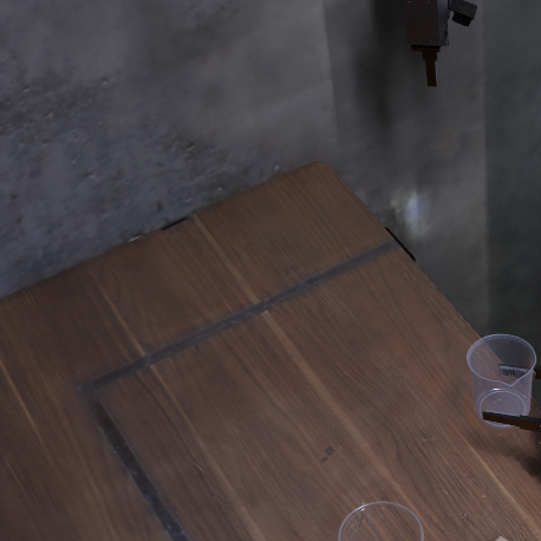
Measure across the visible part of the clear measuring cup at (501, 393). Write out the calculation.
Actual span ≈ 11.4 cm
Edges: (501, 334), (501, 428)
Apparent span = 428 - 334 = 94 px
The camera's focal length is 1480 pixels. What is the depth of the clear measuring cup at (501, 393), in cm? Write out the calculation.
Distance from the camera = focal length × actual span / apparent span = 1480 × 11.4 / 94 = 179.5 cm
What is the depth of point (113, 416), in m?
1.927
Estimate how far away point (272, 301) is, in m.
2.032
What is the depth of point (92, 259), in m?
2.123
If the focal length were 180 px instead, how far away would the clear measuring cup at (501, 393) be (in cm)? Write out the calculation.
Distance from the camera = focal length × actual span / apparent span = 180 × 11.4 / 94 = 21.8 cm
